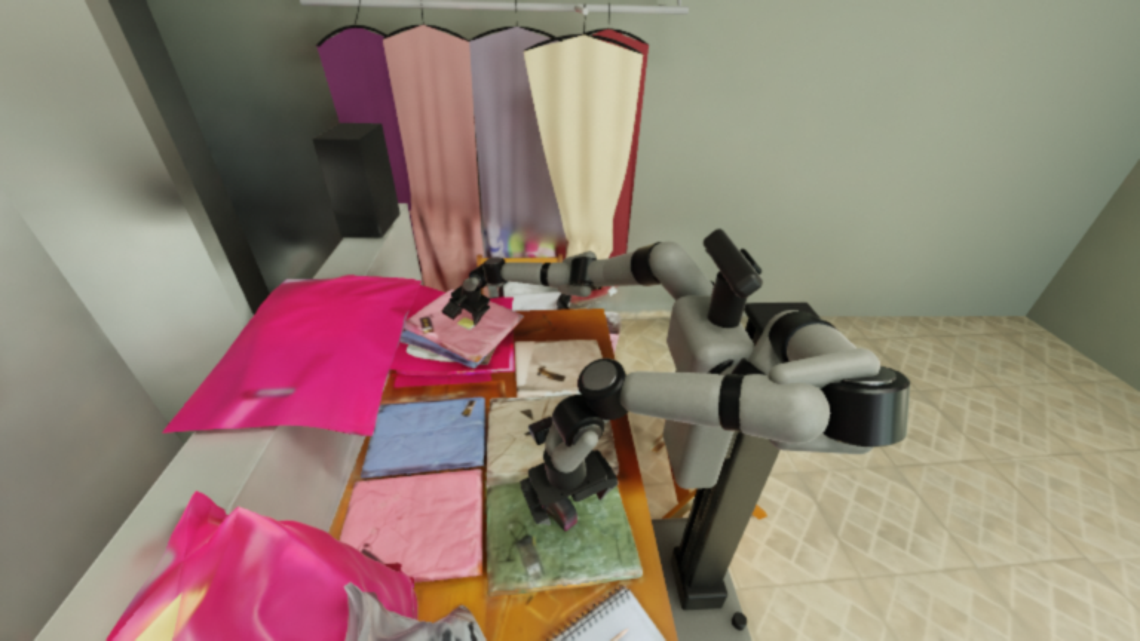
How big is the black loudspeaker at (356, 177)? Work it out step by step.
Real size ≈ 33.1 cm
Edge pixels: (345, 123), (369, 237)
Size in pixels = √((369 − 345)² + (237 − 123)²) = 116 px
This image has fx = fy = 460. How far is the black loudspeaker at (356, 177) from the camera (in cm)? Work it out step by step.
Depth = focal length × real size / size in pixels = 460 × 33.1 / 116 = 131.3 cm
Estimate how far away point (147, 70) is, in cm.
194.4
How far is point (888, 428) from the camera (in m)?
0.456
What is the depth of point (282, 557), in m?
0.593
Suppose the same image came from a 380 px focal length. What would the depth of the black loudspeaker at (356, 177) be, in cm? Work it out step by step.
Depth = focal length × real size / size in pixels = 380 × 33.1 / 116 = 108.4 cm
